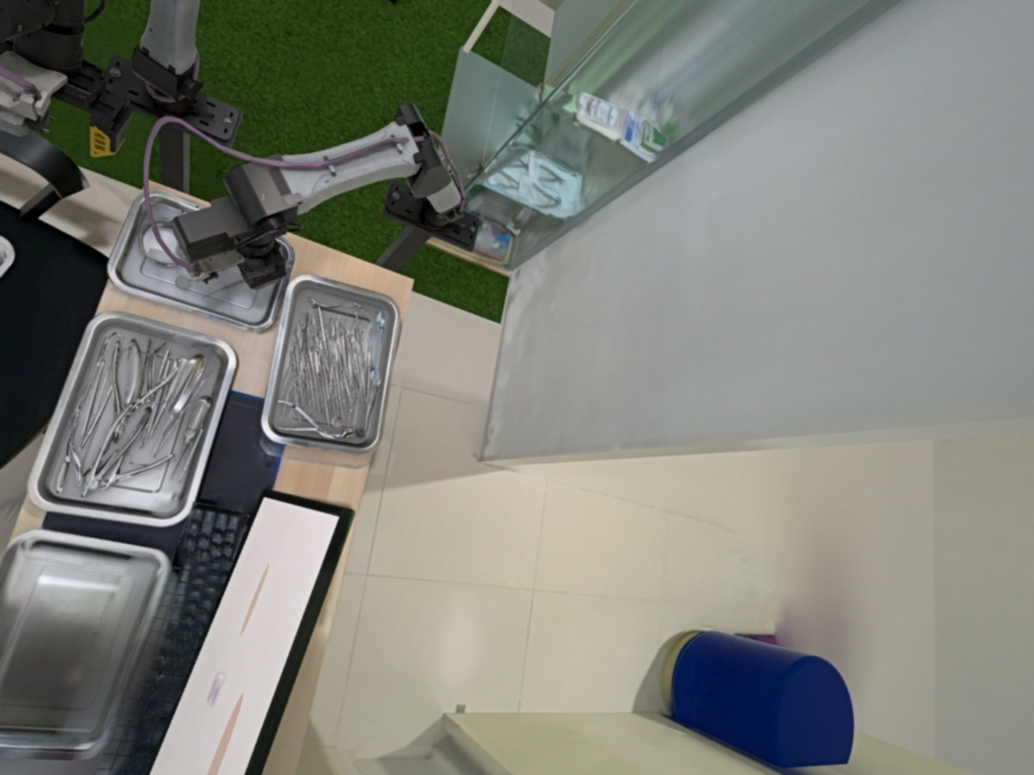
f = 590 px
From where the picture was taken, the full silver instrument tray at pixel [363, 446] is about 1.10 m away.
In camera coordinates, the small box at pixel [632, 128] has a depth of 1.46 m.
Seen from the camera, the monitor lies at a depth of 0.77 m.
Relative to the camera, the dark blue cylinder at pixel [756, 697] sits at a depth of 1.94 m.
